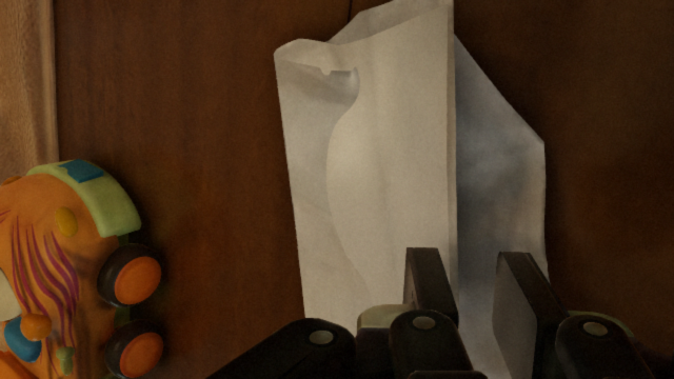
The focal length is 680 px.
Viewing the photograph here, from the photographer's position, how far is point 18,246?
307 mm

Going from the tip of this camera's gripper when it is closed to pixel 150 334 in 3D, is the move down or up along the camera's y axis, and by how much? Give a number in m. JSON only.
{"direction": "down", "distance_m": 0.048}

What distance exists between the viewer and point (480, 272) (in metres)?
0.195

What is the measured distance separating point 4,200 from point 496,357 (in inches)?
9.40

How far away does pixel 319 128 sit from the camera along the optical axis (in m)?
0.224

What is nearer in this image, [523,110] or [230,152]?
[523,110]

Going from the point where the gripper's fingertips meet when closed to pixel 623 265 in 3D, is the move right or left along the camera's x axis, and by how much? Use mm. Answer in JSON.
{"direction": "right", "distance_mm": 44}

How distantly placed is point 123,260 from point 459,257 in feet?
0.573

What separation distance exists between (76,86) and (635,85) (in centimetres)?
27.3

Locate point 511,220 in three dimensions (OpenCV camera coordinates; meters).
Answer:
(0.047, 0.008, 0.186)

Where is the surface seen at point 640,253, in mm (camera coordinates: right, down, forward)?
(77, 16, 174)

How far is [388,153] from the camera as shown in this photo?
0.199 m

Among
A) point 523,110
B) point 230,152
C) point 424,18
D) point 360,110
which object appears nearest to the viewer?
point 424,18

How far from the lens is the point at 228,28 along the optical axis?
0.258 meters

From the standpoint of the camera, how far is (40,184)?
1.054 ft

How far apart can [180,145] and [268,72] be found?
0.226 ft

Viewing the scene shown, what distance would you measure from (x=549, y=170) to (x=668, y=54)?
42 mm

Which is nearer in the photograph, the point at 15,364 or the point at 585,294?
the point at 585,294

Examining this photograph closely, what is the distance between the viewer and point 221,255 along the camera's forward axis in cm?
29.7

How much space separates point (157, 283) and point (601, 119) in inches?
8.99

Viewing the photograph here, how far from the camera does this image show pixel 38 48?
1.150 ft

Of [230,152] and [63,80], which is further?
[63,80]

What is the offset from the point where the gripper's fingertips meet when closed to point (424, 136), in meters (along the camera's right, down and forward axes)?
(-0.009, -0.037, 0.005)

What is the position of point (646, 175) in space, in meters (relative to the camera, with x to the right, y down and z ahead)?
(0.076, -0.004, 0.169)

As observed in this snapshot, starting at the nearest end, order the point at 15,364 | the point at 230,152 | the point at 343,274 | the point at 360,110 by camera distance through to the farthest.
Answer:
1. the point at 360,110
2. the point at 343,274
3. the point at 230,152
4. the point at 15,364

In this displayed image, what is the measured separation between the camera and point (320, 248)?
0.784ft

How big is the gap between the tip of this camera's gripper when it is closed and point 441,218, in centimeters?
1.8
